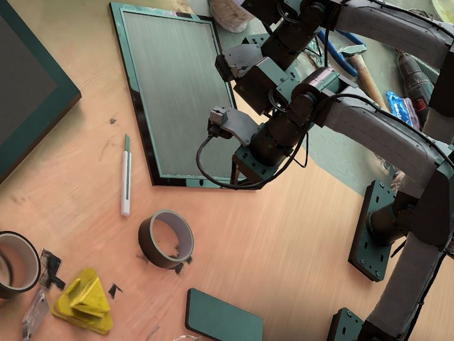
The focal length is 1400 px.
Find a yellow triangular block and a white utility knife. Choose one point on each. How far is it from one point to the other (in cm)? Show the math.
Yellow triangular block: at (78, 304), depth ≈ 197.3 cm
White utility knife: at (125, 185), depth ≈ 213.4 cm
Difference in the image plane ≈ 17.5 cm
Depth difference = 213.4 - 197.3 = 16.1 cm
Distance = √(difference in the image plane² + depth difference²) = √(17.5² + 16.1²) = 23.8 cm
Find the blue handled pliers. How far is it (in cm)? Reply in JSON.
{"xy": [335, 57], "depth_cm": 265.7}
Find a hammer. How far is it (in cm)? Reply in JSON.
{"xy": [363, 70], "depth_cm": 268.5}
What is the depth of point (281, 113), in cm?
209.2
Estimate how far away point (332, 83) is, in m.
2.05
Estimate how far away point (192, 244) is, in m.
2.15
